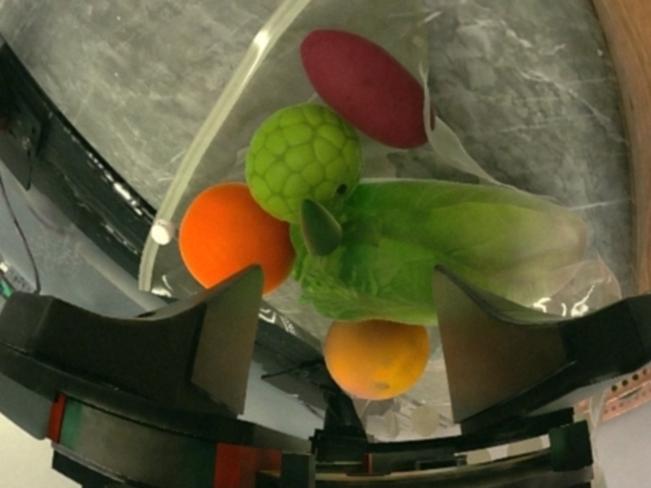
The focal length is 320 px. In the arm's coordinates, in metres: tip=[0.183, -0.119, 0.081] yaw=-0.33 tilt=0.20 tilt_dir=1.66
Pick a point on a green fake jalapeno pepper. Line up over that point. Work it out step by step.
Green fake jalapeno pepper: pixel (316, 229)
Spot straight below the gripper: (351, 221)
Gap right in the picture ≈ -0.014 m
Gap up in the picture ≈ 0.011 m, after correcting for the viewing angle (in raw pixels, the point is below the landing spot)
Picture right, in the arm's axes = (cos(yaw), sin(yaw)) = (cos(-0.33), sin(-0.33)) = (0.946, -0.324)
Picture up, in the arm's axes = (-sin(yaw), cos(yaw)) = (0.324, 0.946)
Move = gap right · picture right + gap up · picture up = -0.014 · (0.946, -0.324) + 0.011 · (0.324, 0.946) = (-0.010, 0.015) m
Target = tip + move = (0.183, -0.119) + (-0.010, 0.015) = (0.173, -0.104) m
Distance to move = √((-0.010)² + 0.015²) = 0.018 m
Lined up to begin with (within 0.02 m)? 0.018 < 0.02, so yes
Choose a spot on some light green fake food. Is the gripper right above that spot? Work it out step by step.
Light green fake food: pixel (313, 153)
Spot straight below the gripper: (351, 221)
Gap right in the picture ≈ -0.016 m
Gap up in the picture ≈ 0.039 m
Picture right, in the arm's axes = (cos(yaw), sin(yaw)) = (cos(-0.33), sin(-0.33)) = (0.946, -0.324)
Picture up, in the arm's axes = (-sin(yaw), cos(yaw)) = (0.324, 0.946)
Move = gap right · picture right + gap up · picture up = -0.016 · (0.946, -0.324) + 0.039 · (0.324, 0.946) = (-0.003, 0.042) m
Target = tip + move = (0.183, -0.119) + (-0.003, 0.042) = (0.180, -0.077) m
Distance to move = √((-0.003)² + 0.042²) = 0.042 m
Lined up (within 0.02 m)? 0.042 ≥ 0.02, so no
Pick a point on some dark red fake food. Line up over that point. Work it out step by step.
Dark red fake food: pixel (382, 84)
Spot straight below the gripper: (351, 221)
Gap right in the picture ≈ 0.014 m
Gap up in the picture ≈ 0.068 m
Picture right, in the arm's axes = (cos(yaw), sin(yaw)) = (cos(-0.33), sin(-0.33)) = (0.946, -0.324)
Picture up, in the arm's axes = (-sin(yaw), cos(yaw)) = (0.324, 0.946)
Move = gap right · picture right + gap up · picture up = 0.014 · (0.946, -0.324) + 0.068 · (0.324, 0.946) = (0.035, 0.060) m
Target = tip + move = (0.183, -0.119) + (0.035, 0.060) = (0.218, -0.059) m
Distance to move = √(0.035² + 0.060²) = 0.069 m
Lined up to begin with (within 0.02 m)? 0.069 ≥ 0.02, so no
